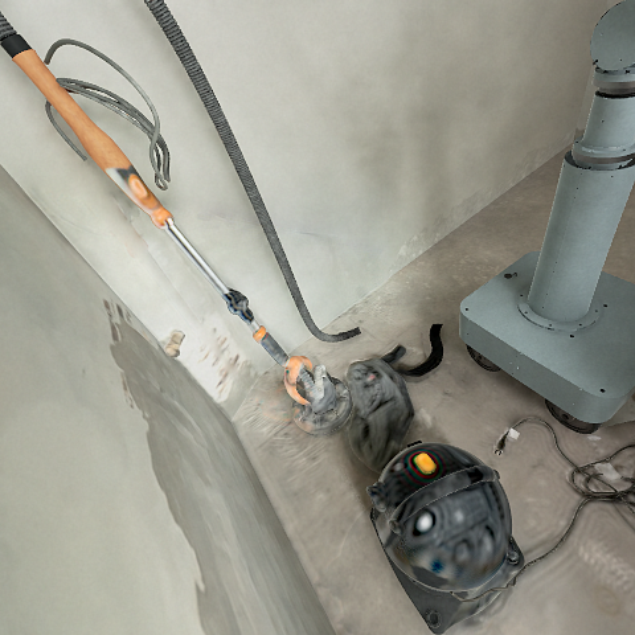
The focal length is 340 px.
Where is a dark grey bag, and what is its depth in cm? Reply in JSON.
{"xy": [373, 429], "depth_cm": 129.7}
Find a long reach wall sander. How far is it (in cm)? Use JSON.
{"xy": [315, 410], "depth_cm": 136.2}
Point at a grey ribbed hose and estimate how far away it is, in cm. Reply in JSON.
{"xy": [191, 66], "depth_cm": 83.1}
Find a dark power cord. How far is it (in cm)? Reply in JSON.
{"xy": [603, 468], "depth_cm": 110.2}
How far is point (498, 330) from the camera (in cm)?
116.1
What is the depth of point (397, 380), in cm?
146.9
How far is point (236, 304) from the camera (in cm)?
108.0
